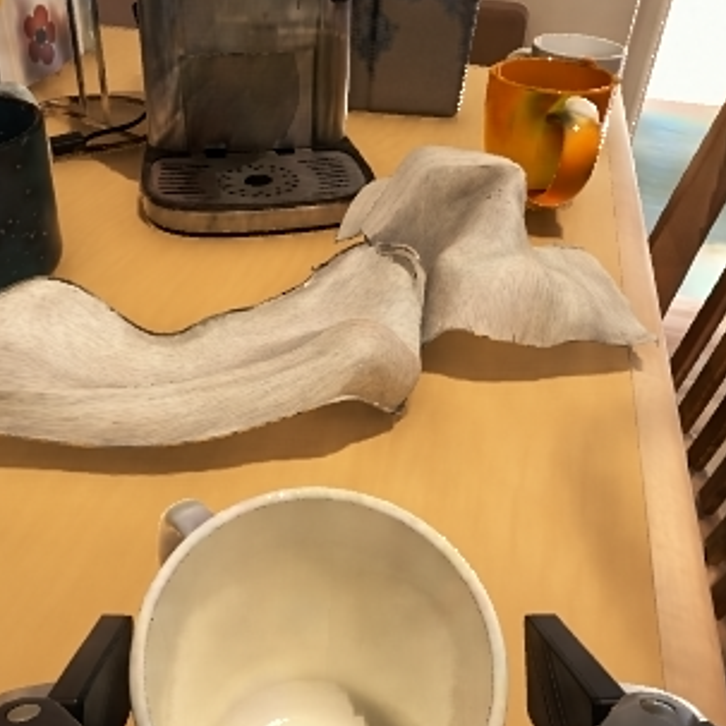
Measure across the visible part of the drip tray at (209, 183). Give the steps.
True size: about 15.2 cm
Edge pixels: (153, 181), (361, 171)
Size in the image = sqrt((361 - 153)^2 + (181 - 171)^2) = 208 px
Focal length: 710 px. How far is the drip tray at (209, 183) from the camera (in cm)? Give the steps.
Distance = focal length * true size / size in the image = 710 * 15.2 / 208 = 51.9 cm
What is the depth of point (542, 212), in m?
0.520
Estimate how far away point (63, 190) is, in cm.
53.5
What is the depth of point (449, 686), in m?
0.172
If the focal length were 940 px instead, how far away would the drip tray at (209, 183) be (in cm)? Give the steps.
Distance = focal length * true size / size in the image = 940 * 15.2 / 208 = 68.7 cm
